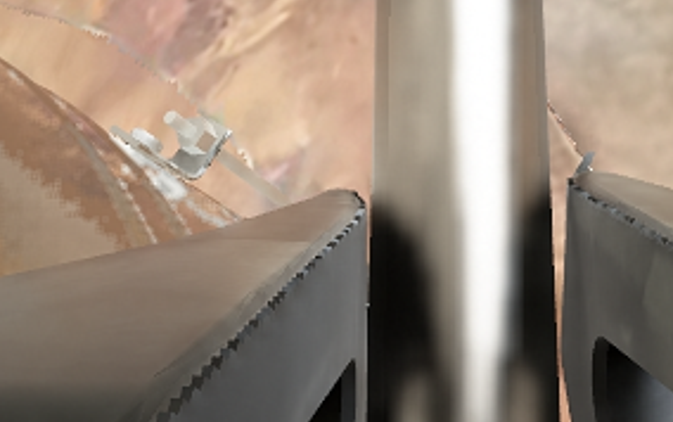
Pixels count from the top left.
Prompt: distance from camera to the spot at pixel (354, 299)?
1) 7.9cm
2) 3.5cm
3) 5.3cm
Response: 1

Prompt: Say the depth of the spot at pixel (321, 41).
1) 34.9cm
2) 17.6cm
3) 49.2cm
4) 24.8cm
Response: 3

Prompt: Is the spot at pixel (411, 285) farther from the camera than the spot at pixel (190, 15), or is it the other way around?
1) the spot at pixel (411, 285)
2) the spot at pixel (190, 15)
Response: 2

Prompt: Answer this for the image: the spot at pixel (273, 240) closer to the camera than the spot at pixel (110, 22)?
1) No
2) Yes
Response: 2

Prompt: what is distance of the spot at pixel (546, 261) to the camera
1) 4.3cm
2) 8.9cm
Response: 2

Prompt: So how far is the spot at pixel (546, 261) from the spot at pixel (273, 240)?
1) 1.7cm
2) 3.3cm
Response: 2

